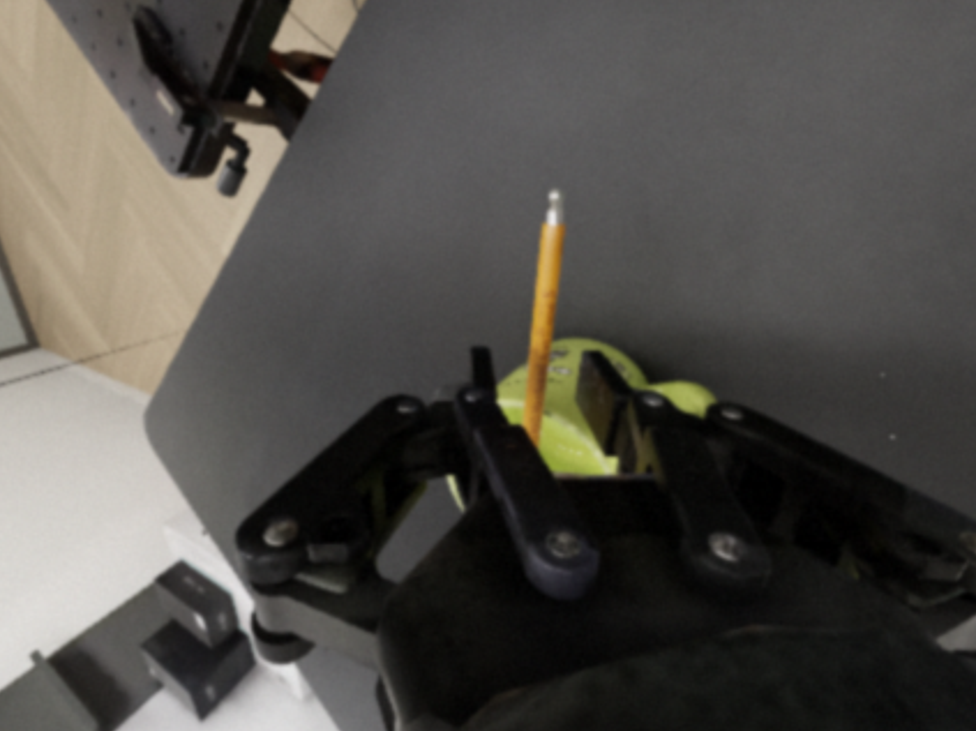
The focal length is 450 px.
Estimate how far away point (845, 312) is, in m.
0.202
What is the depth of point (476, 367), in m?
0.148
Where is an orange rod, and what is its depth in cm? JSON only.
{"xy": [538, 337], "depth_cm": 17.0}
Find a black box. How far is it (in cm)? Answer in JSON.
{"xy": [192, 669], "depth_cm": 97.1}
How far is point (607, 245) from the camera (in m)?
0.246
